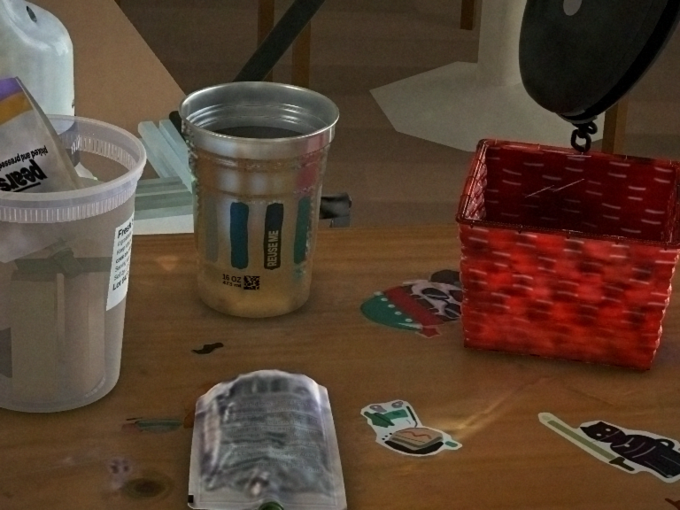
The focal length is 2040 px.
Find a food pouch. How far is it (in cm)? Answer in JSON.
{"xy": [246, 452], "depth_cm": 107.0}
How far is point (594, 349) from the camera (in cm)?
120.4
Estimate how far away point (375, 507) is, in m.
1.06
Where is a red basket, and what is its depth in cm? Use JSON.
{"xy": [563, 221], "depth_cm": 129.9}
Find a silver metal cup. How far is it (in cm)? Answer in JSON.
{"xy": [255, 130], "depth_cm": 127.5}
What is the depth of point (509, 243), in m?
1.18
